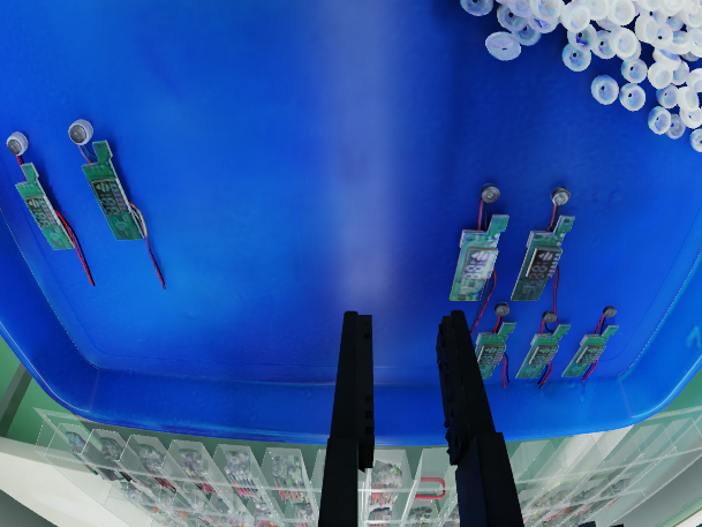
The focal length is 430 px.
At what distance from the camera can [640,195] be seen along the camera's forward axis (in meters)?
0.128

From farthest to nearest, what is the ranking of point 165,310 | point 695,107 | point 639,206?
point 165,310 > point 639,206 > point 695,107

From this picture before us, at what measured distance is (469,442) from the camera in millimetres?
86

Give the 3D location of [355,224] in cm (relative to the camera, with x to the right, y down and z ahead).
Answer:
(0.2, -1.3, 14.2)

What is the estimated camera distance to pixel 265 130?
121 mm

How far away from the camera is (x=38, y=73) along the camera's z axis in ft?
0.343

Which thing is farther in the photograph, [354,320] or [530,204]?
[530,204]

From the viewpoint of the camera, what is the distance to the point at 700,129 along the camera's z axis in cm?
10.7

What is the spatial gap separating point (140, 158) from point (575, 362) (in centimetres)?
20.5

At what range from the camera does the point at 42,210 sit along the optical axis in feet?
0.430

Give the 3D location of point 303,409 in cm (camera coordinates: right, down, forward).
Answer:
(-2.3, 6.9, 19.6)

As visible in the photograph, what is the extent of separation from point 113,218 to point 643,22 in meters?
0.177

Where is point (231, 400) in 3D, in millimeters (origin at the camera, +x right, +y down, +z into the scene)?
(-59, 67, 198)

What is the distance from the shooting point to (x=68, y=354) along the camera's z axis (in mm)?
188

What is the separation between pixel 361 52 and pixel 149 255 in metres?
0.106

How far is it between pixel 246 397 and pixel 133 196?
0.365 feet

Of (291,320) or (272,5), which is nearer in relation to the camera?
(272,5)

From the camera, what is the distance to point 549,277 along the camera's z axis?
0.495ft

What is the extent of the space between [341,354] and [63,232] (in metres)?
0.120

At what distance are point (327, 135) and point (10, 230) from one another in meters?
0.141

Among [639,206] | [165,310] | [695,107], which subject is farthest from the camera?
[165,310]

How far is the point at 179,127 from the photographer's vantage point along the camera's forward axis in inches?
4.72

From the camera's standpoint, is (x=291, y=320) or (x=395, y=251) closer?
(x=395, y=251)
